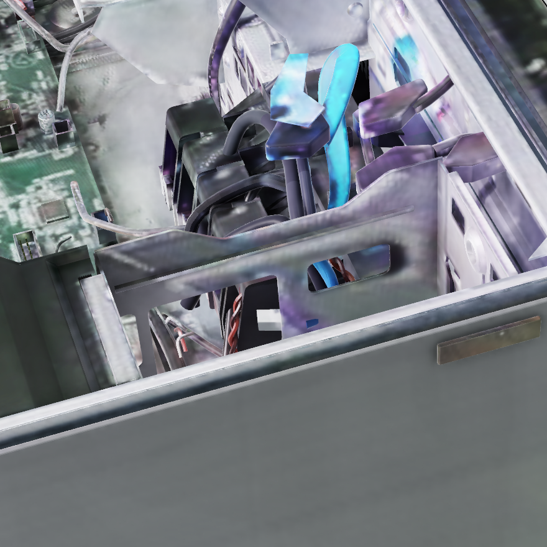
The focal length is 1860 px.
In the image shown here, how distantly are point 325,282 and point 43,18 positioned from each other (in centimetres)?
31.6

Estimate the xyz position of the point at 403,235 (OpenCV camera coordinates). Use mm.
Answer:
(42, -12, 600)

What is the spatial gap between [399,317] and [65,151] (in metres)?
0.314

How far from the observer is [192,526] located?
0.546 metres

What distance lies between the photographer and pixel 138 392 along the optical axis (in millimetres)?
505

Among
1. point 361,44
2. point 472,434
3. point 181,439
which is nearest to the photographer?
point 181,439

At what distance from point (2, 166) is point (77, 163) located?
1.26 inches

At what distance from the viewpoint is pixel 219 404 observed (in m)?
0.511

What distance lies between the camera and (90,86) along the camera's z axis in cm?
84.1

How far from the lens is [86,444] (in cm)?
50.5

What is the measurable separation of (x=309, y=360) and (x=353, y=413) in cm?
2.4

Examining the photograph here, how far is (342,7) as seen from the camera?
0.696 meters

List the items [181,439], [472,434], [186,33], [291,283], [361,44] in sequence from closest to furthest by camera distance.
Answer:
[181,439] → [472,434] → [291,283] → [361,44] → [186,33]

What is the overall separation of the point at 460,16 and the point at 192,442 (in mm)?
182

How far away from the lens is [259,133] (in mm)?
691

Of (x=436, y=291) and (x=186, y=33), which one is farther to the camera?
(x=186, y=33)

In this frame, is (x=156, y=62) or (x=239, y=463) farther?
(x=156, y=62)

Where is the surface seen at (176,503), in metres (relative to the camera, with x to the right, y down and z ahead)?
(-0.028, 0.066, 0.536)

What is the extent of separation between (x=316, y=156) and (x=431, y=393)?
0.499 feet

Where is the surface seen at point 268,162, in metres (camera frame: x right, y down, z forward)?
(-0.002, -0.041, 0.682)

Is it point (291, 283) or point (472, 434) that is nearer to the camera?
point (472, 434)

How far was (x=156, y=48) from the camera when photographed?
75.9cm

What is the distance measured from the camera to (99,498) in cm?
52.3
